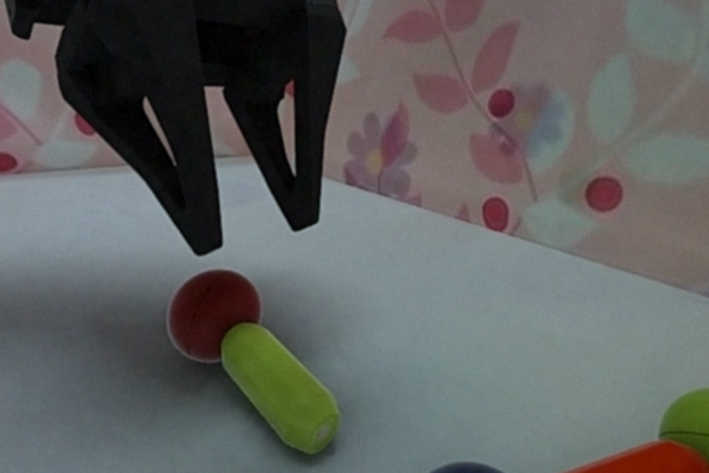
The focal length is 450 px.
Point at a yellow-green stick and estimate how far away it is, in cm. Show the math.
Pixel: (262, 362)
Endpoints: (225, 335), (330, 440)
Size in pixels = √((330 − 225)² + (440 − 335)²) = 148 px
Physical size ≈ 5.1 cm
Depth = focal length × physical size / size in pixels = 450 × 5.1 / 148 = 15.5 cm
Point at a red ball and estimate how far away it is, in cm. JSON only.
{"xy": [213, 302], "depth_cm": 16.1}
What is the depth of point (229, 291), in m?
0.166
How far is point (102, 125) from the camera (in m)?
0.147
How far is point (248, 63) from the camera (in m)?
0.184
